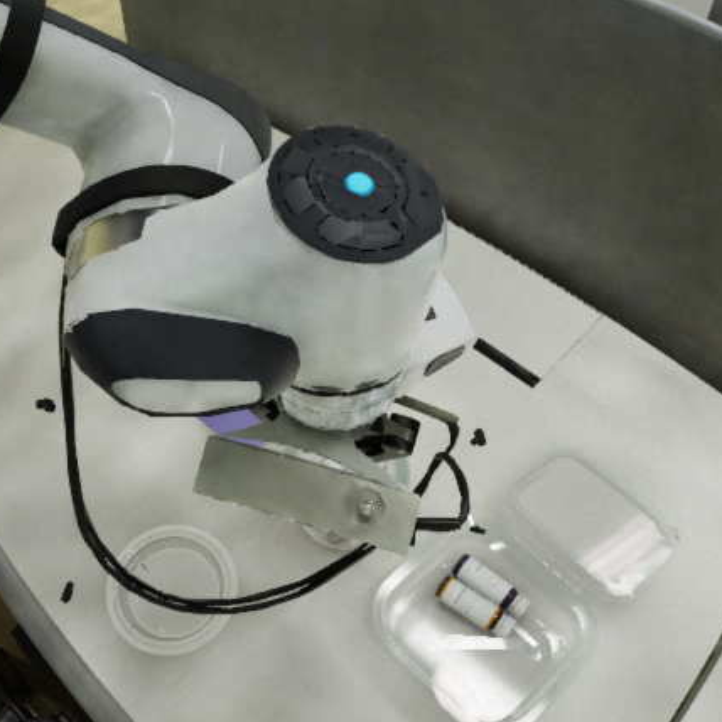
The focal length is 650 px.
The camera's distance to the spot at pixel (650,181) is greater than its distance to the white bottle at pixel (493,613) by 14 cm.
The range from the camera to the spot at pixel (238,581) is 60 cm.
For the spot at pixel (252,194) versus the spot at pixel (721,132), the deeper object is the spot at pixel (721,132).
distance from the white bottle at pixel (493,613) to the spot at pixel (204,252) is roughly 44 cm
In the comparison between the spot at pixel (589,404) and the spot at pixel (204,252), the closer to the camera is the spot at pixel (204,252).
The spot at pixel (166,491) appears at a camera distance of 66 cm.
